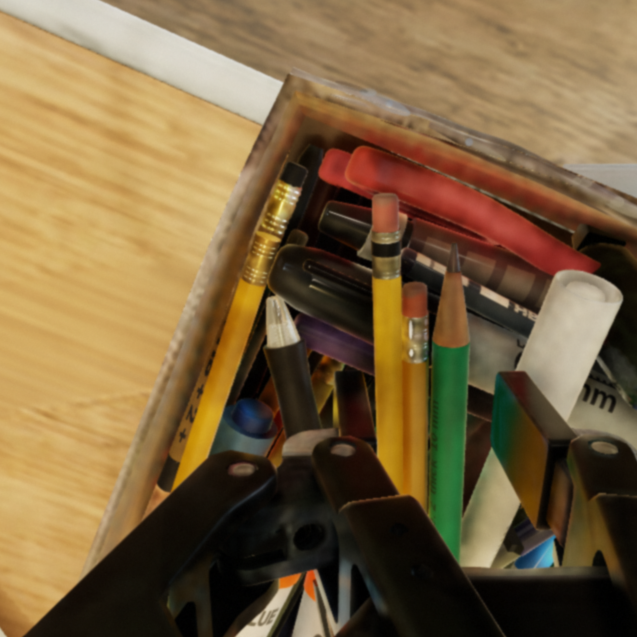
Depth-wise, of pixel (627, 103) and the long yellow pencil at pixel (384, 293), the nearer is the long yellow pencil at pixel (384, 293).
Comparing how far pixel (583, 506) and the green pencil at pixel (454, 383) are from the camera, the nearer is pixel (583, 506).
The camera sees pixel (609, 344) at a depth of 0.179m.
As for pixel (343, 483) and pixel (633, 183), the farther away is pixel (633, 183).
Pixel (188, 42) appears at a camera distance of 0.239m.
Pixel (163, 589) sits 0.088m from the camera.
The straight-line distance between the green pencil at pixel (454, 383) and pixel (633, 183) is 0.661m.
